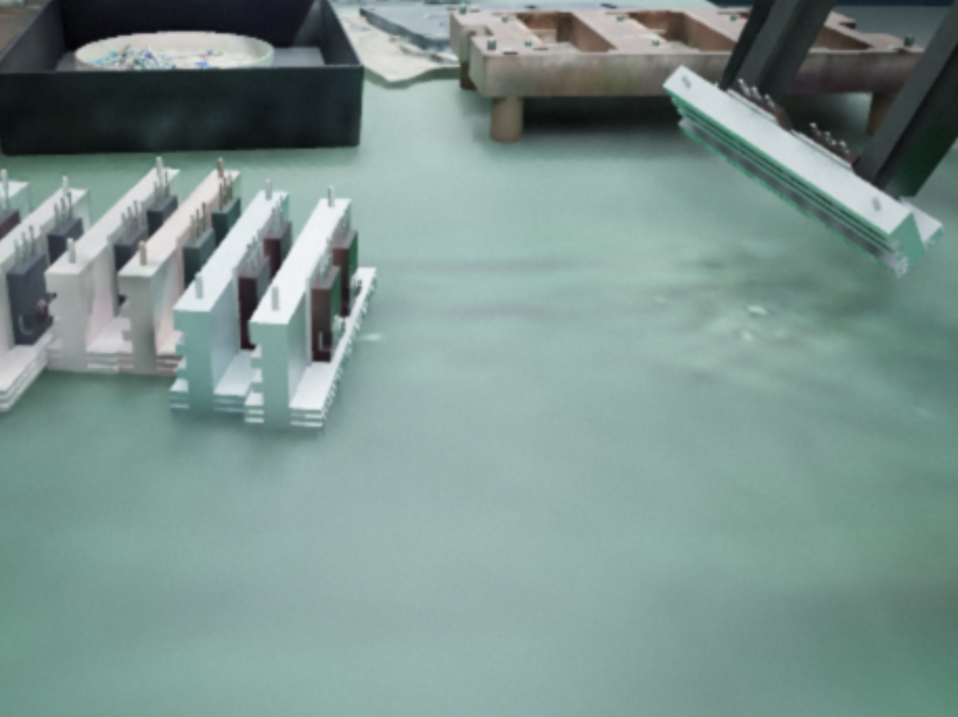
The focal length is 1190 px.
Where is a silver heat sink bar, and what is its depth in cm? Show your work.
Pixel: (747, 128)
Endpoints: (672, 75), (928, 250)
Size in the image = √((928 - 672)² + (250 - 75)²) = 310 px
Physical size ≈ 9.7 cm
Distance = focal length · physical size / size in the image = 1190 · 9.7 / 310 = 37.2 cm
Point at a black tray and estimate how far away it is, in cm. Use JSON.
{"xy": [26, 80], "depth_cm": 48.8}
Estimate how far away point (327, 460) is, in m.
0.276
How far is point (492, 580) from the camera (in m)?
0.235
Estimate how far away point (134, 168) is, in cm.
48.9
